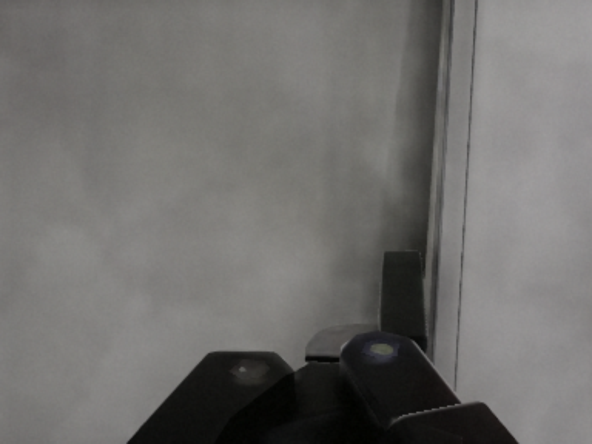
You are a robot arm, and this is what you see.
Determine the lateral and vertical displacement of the end effector required to align it with the surface at (401, 39) in the gripper's frame. Report lengths in inches.
Answer:
left by 1.1, up by 2.0
From the fingertips, how far forward (along the gripper axis) is the surface at (262, 184), in inches? Just the number.
Answer:
0.5
Looking at the image, does the surface at (262, 184) sit to the right of the end effector? Return a boolean.
Answer:
False
What's the range from the camera to the surface at (376, 275), in inches? Just the number.
Answer:
7.2
Homework: in the wrist camera image, how far above or below the gripper axis is the surface at (262, 184), in inches?
Answer:
up by 0.8
to reach the surface at (376, 275) do the jaws go right? Return a boolean.
Answer:
False
